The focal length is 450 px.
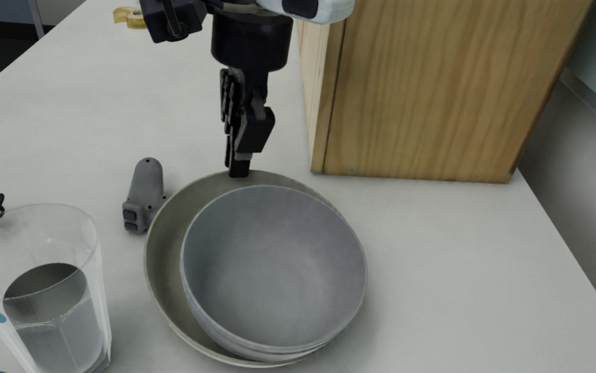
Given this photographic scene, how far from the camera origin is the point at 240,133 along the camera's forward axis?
43.4cm

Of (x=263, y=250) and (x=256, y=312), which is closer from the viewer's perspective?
(x=256, y=312)

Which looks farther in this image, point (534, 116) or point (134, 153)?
point (134, 153)

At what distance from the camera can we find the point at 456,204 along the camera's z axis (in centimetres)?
63.9

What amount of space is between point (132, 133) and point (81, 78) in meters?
0.217

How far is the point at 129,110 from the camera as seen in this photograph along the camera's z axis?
0.757 metres

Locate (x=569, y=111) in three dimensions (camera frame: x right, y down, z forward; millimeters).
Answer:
(414, -115, 690)

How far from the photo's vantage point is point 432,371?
0.436 m

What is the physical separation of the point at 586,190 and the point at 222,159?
525 mm

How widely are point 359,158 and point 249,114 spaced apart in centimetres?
27.3

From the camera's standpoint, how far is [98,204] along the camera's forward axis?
57.5 centimetres

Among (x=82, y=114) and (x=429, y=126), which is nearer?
(x=429, y=126)

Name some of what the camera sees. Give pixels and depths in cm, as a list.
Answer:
- grey bowl (287, 288): 46.6 cm
- grey game controller (147, 180): 55.5 cm

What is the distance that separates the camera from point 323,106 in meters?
0.597

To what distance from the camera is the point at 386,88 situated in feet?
1.911

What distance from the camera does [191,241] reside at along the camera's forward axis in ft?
1.376

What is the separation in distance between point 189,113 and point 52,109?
0.716 feet

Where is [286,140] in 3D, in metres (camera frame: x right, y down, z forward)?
(-0.019, -0.075, 0.729)
